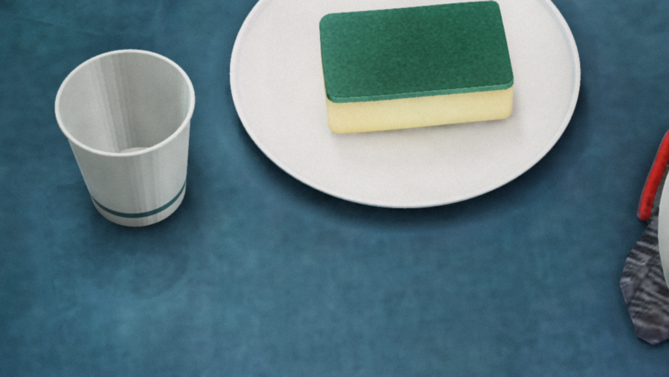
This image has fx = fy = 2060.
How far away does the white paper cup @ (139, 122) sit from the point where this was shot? about 115.3 centimeters
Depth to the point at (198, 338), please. about 109.2 centimeters
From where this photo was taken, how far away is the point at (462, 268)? about 111.6 centimeters
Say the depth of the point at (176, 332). about 109.4 centimeters
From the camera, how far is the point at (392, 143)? about 116.6 centimeters
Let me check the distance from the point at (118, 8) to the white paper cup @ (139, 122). about 11.4 centimeters
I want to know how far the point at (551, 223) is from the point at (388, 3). about 18.4 centimeters
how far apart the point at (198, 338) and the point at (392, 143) about 16.6 centimeters
